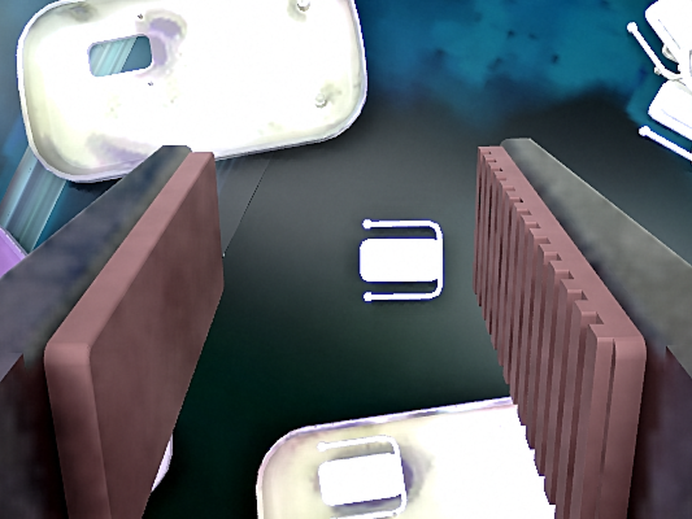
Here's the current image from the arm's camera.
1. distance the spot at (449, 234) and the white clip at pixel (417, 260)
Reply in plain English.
That's roughly 0.5 inches.
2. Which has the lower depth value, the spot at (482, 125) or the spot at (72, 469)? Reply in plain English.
That's the spot at (72, 469).
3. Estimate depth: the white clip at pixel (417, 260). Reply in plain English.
The depth is 8.3 inches.
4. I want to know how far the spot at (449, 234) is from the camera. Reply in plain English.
Approximately 8.4 inches.
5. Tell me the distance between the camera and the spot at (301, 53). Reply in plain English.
Somewhere near 8.6 inches.
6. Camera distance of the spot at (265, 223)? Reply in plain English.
It's roughly 8.5 inches from the lens.
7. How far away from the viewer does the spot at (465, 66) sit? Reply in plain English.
8.6 inches or so.
